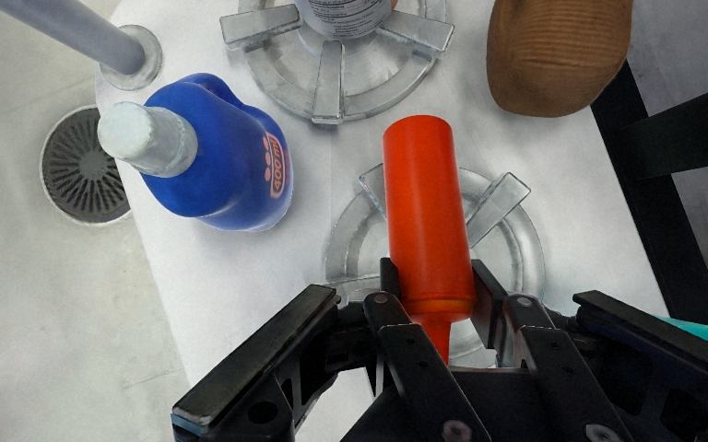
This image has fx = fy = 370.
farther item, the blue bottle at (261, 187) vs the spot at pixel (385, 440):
the blue bottle at (261, 187)
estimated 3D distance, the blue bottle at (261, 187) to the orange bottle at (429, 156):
8.0 centimetres
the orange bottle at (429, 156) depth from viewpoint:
16.3 centimetres
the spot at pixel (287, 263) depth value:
24.1 centimetres
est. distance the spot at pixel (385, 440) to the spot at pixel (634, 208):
64.8 centimetres
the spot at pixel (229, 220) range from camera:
18.1 centimetres
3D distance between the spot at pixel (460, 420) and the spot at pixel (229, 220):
14.4 centimetres
